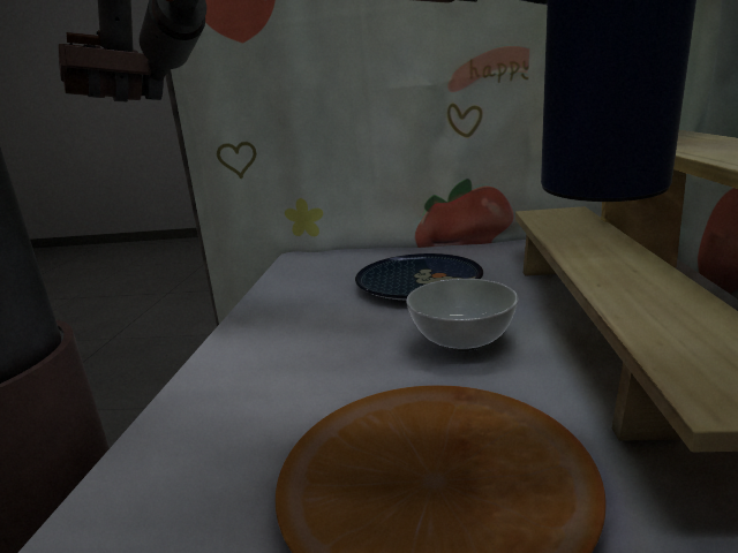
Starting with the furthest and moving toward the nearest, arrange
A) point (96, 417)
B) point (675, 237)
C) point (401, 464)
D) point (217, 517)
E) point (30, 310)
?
point (675, 237) > point (96, 417) > point (30, 310) > point (401, 464) > point (217, 517)

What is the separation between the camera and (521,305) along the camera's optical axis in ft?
2.02

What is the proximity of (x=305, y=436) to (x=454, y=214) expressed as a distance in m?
0.56

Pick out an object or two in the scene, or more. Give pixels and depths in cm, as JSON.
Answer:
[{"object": "navy thermos", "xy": [625, 75], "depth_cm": 23.1}, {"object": "white bowl", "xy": [446, 322], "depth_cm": 48.1}]

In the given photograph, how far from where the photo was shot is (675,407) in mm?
291

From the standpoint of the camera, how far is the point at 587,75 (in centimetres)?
23.8

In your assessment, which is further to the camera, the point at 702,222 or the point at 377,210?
the point at 377,210

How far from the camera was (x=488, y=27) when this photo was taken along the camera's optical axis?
0.77 meters

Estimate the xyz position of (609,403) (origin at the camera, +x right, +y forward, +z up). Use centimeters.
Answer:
(19.3, 41.8, -10.2)

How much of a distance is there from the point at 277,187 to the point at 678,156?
60.7 cm

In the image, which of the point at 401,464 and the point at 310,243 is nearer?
the point at 401,464

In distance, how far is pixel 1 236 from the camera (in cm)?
37.9

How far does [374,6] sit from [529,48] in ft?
0.78

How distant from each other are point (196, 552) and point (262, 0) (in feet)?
2.46

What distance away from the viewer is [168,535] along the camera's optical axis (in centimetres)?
33.0

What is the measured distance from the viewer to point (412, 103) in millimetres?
802

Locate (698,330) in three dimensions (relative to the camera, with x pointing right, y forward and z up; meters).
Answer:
(0.236, 0.373, -0.038)

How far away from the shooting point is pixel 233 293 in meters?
0.95
